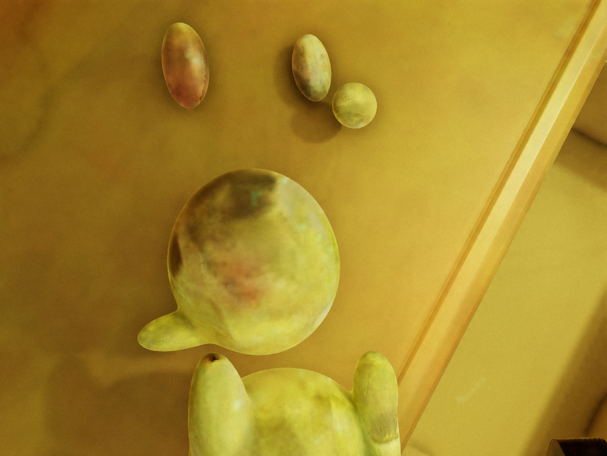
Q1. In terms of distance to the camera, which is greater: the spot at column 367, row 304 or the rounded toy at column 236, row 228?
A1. The spot at column 367, row 304

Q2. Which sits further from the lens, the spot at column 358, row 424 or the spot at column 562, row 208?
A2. The spot at column 562, row 208

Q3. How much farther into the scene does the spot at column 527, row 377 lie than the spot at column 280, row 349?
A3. 39.1 centimetres

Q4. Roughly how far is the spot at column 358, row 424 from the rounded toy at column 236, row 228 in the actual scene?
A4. 5.3 centimetres

